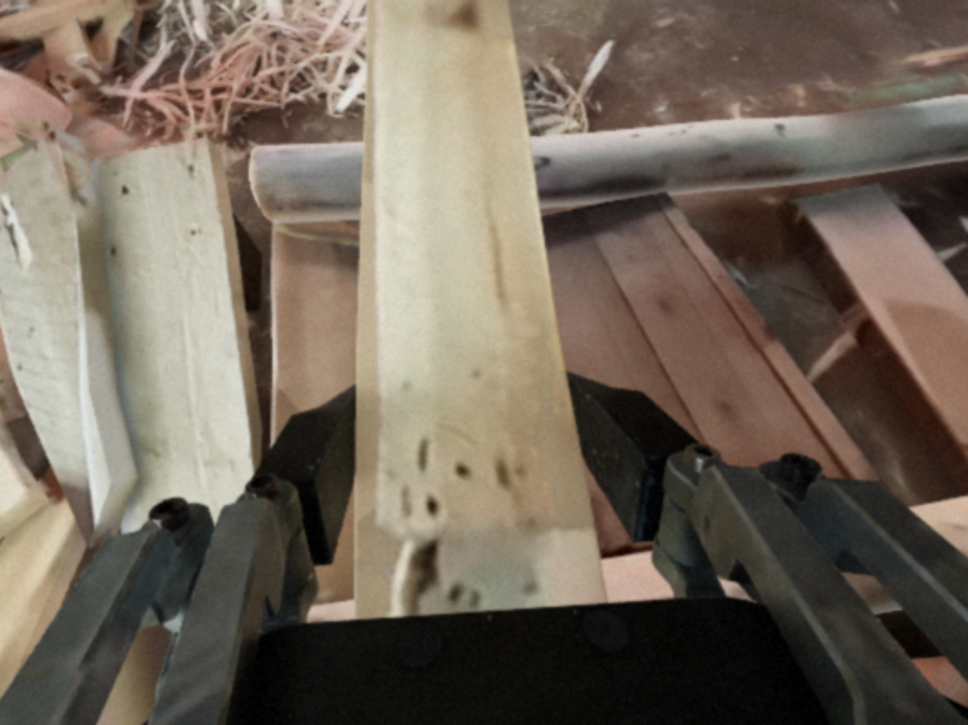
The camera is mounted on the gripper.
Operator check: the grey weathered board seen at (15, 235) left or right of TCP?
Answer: Left.
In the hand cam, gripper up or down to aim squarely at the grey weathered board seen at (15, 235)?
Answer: Up.
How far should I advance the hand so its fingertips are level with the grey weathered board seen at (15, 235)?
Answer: 0.133 m.
